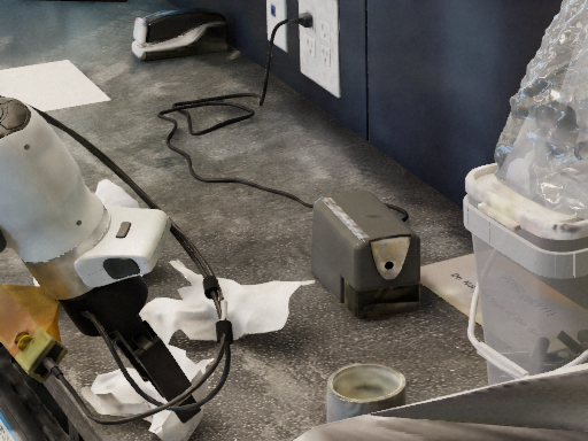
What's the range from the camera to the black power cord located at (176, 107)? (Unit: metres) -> 2.86 meters
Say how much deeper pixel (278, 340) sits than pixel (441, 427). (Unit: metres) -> 0.81 meters
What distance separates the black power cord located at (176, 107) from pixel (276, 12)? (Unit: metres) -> 0.24 meters
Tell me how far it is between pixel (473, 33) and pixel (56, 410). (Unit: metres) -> 0.80 meters
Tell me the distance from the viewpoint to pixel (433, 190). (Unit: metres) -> 2.58 meters
